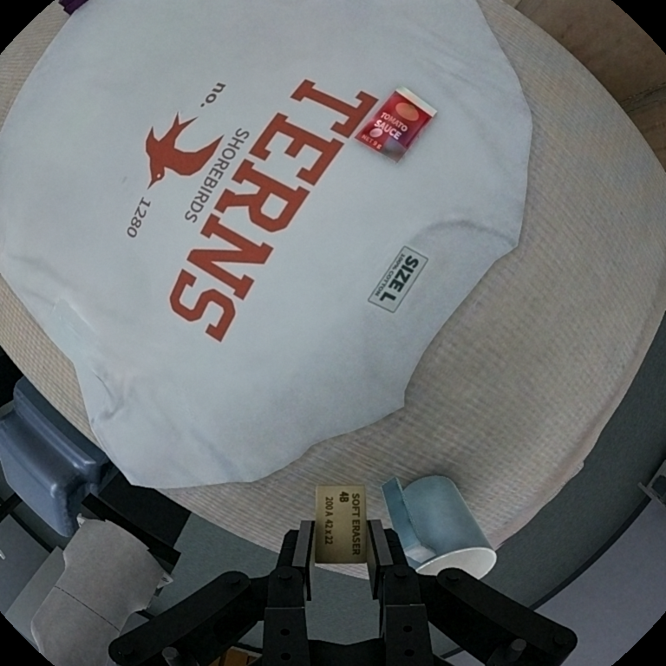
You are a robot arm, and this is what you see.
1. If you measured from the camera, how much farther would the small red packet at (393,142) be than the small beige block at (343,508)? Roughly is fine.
Approximately 6 cm
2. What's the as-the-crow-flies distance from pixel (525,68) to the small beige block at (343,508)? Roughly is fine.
Approximately 40 cm
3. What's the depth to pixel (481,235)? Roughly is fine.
Approximately 21 cm
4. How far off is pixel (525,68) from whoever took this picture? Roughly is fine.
Approximately 17 cm
